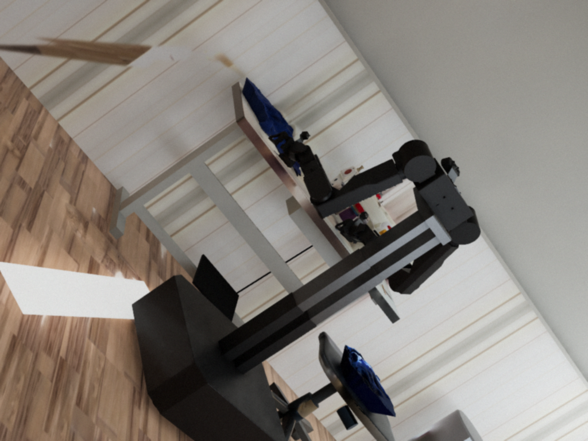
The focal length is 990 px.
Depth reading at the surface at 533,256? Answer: The camera sees the surface at 533,256 at a depth of 5.11 meters.
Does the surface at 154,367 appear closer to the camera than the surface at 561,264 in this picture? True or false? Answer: True.
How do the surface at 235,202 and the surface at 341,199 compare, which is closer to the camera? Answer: In this photo, of the surface at 235,202 and the surface at 341,199, the one closer to the camera is the surface at 341,199.
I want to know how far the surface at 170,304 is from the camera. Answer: From where the picture was taken, the surface at 170,304 is about 3.75 meters away.
